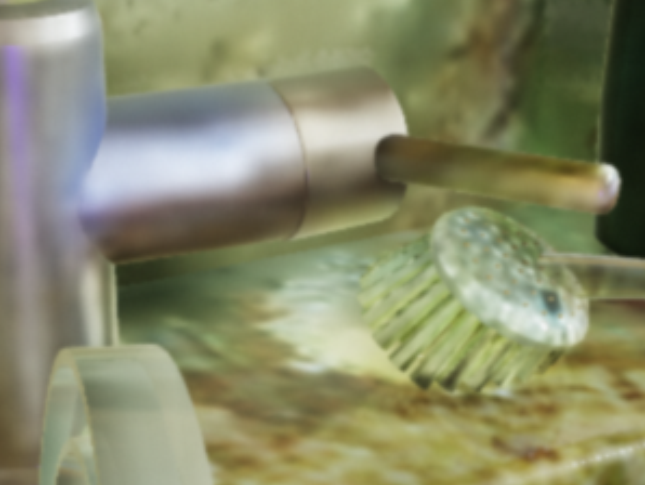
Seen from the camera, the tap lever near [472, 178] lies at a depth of 37.4 centimeters.
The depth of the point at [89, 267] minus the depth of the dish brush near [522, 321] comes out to -5.5 centimeters.
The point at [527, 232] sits 44.5 centimeters from the camera.
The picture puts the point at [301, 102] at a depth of 38.0 centimeters.
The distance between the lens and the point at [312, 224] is 38.5 centimeters.
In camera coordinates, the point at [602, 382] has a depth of 43.0 centimeters.
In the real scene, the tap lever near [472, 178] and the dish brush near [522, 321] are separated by 5.6 centimeters, point to point.
